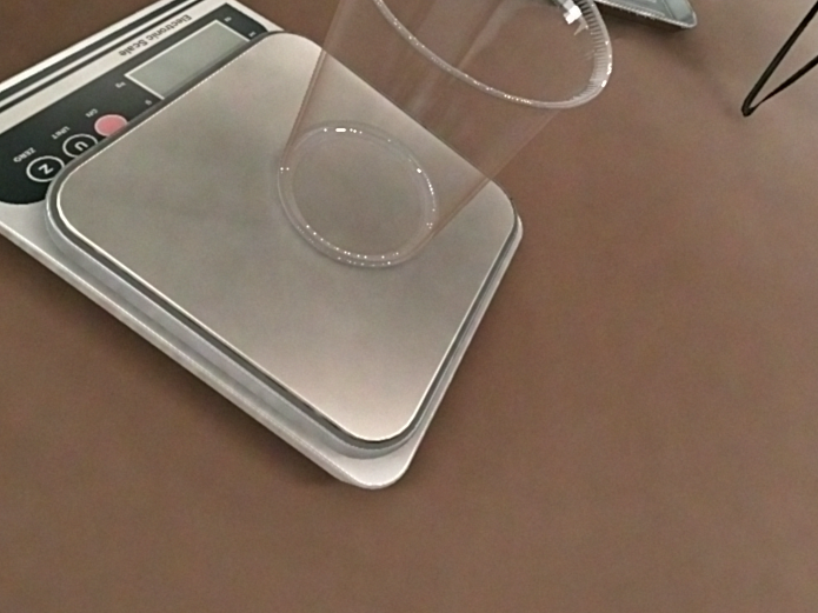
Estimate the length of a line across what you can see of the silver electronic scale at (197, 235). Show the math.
True size ~ 19.4 cm
Edges: (49, 58), (461, 357)
Size in the image = sqrt((461 - 49)**2 + (357 - 58)**2) = 509 px
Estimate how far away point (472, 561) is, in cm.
19.8
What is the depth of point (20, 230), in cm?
16.3
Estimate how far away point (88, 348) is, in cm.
17.9
